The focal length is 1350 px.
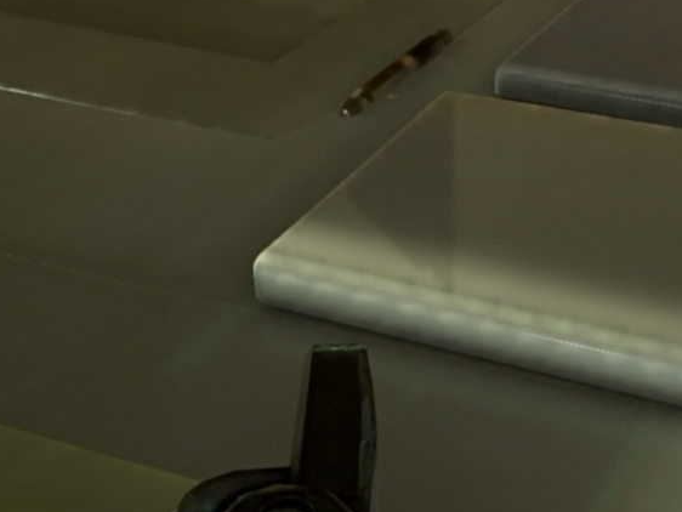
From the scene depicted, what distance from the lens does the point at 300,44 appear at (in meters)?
0.489

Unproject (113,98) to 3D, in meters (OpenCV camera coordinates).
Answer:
(-0.072, -0.050, 0.434)

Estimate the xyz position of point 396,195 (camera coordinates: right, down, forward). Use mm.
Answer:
(14, -15, 338)

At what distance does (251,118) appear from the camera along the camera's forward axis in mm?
417

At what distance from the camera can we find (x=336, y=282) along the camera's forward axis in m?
0.307

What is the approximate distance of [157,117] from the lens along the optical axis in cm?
42.1

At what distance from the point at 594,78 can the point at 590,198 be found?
86mm

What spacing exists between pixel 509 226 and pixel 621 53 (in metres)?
0.124

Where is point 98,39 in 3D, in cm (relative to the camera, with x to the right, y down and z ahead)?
(-8.4, -7.5, 47.9)

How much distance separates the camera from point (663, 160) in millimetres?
347

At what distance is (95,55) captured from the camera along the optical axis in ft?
1.530

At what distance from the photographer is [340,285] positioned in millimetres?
306

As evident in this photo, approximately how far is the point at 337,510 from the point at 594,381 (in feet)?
0.551

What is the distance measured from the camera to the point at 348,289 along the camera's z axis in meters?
0.305

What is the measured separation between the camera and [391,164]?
35.4cm

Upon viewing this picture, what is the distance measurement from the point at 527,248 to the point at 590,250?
0.048 feet
